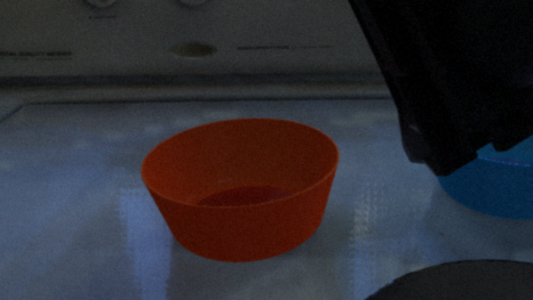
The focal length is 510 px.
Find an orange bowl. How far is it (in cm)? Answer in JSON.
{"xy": [273, 173], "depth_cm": 37.2}
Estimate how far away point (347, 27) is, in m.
0.524
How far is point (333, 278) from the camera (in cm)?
28.3
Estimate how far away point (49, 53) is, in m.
0.531
